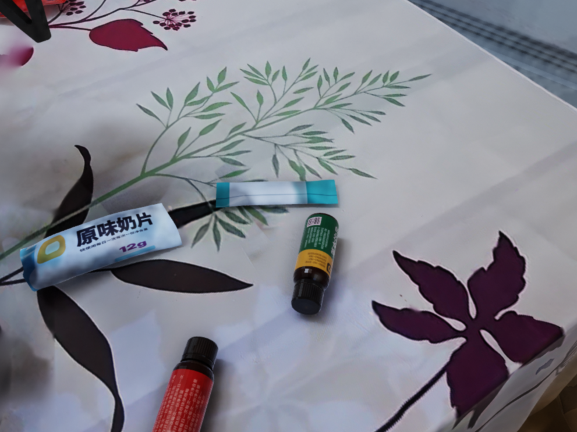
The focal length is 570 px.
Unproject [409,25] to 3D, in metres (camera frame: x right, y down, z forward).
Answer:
(0.131, -0.207, 0.616)

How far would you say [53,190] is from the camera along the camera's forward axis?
1.467 feet

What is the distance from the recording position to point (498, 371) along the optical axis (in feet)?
1.156

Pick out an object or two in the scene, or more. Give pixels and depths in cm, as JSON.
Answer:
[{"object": "small bottle", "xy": [187, 393], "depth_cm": 31.4}]

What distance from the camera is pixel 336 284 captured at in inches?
15.47

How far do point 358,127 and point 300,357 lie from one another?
9.02 inches

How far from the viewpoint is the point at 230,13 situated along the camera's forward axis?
24.69 inches

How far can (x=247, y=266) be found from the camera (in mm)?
403

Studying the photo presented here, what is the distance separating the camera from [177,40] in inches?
23.08

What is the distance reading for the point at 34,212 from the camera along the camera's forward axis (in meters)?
0.432

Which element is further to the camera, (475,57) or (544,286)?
(475,57)

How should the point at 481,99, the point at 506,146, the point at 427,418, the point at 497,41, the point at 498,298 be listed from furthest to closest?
the point at 497,41 > the point at 481,99 > the point at 506,146 > the point at 498,298 > the point at 427,418

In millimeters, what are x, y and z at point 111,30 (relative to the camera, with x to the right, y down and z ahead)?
(-186, -195, 599)

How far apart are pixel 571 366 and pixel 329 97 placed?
36.4cm

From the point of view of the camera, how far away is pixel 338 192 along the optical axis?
45.1cm

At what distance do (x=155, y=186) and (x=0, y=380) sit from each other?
0.177m

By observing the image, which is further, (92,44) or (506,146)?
(92,44)

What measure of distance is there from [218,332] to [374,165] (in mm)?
196
